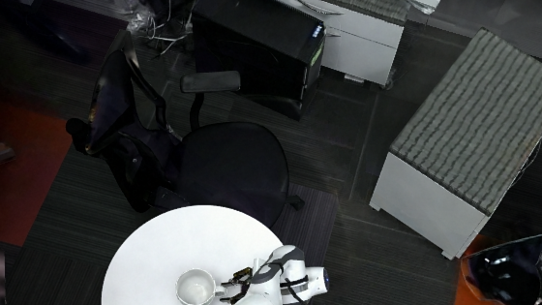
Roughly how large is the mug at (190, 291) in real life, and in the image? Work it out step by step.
Actual size ≈ 12.6 cm
Opposite edges: (178, 299), (213, 278)
Apparent size = √((213 - 178)² + (299 - 278)²) = 41 px
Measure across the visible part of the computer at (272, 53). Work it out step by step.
Actual size ≈ 60.0 cm
Opposite edges: (191, 14), (318, 76)
Apparent size = √((318 - 191)² + (76 - 14)²) = 141 px
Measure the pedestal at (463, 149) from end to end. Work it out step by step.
Actual size ≈ 90.4 cm
Opposite edges: (406, 225), (533, 58)
Apparent size = √((533 - 406)² + (225 - 58)²) = 210 px
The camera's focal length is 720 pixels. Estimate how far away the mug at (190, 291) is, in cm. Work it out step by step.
Distance = focal length × actual size / apparent size = 720 × 12.6 / 41 = 221.3 cm
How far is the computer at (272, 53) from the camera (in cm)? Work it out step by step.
Distance = focal length × actual size / apparent size = 720 × 60.0 / 141 = 306.4 cm
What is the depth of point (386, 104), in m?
3.584
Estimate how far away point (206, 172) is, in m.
2.733
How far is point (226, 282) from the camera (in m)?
2.253
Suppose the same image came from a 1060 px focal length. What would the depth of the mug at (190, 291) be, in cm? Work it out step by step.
Distance = focal length × actual size / apparent size = 1060 × 12.6 / 41 = 325.8 cm
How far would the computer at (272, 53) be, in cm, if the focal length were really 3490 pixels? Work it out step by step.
Distance = focal length × actual size / apparent size = 3490 × 60.0 / 141 = 1485.1 cm
